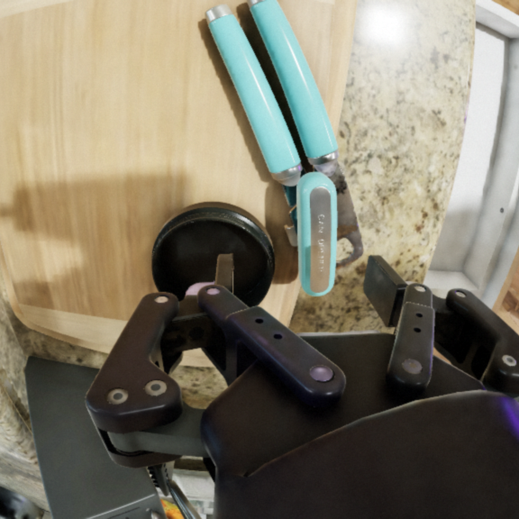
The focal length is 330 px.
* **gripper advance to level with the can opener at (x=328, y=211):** 3.5 centimeters.
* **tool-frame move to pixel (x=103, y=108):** Left by 13.2 centimeters; up by 8.9 centimeters; forward by 7.5 centimeters.
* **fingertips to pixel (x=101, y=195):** Left by 14.1 centimeters; up by 2.1 centimeters; forward by 8.2 centimeters.
